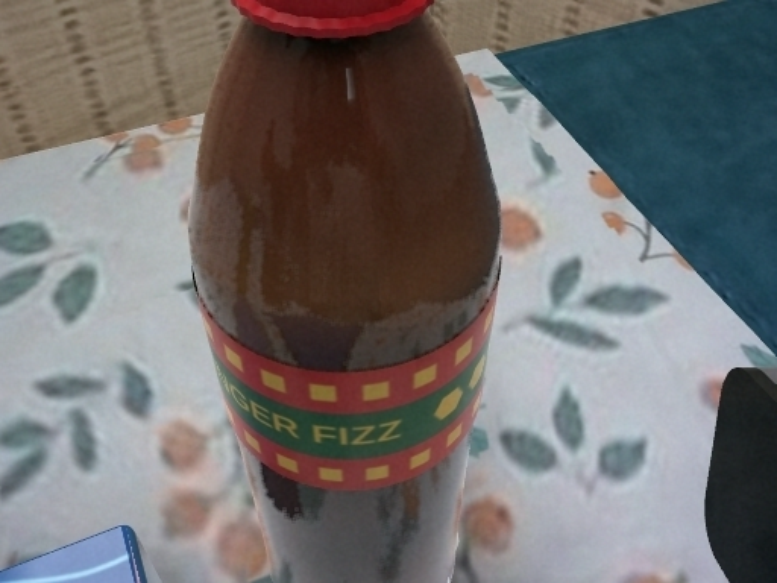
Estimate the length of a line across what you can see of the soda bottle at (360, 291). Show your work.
Physical size ≈ 5.8 cm
Edge pixels: (196, 291), (497, 291)
Apparent size = 497 − 196 = 301 px
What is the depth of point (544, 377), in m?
0.354
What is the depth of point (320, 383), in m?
0.152
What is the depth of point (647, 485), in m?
0.320
